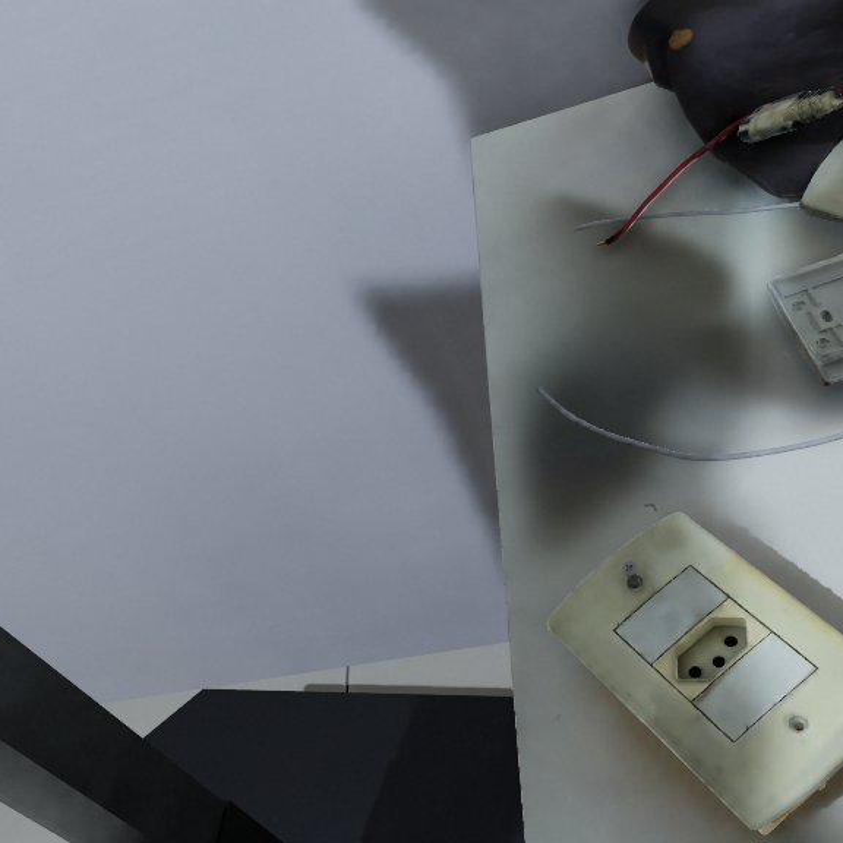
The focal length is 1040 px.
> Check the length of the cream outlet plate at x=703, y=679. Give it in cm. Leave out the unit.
11.7
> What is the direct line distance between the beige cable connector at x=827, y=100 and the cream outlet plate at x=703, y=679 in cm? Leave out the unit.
32.3
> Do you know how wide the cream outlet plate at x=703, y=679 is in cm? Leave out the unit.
7.7
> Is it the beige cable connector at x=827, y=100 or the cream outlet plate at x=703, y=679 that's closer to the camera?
cream outlet plate
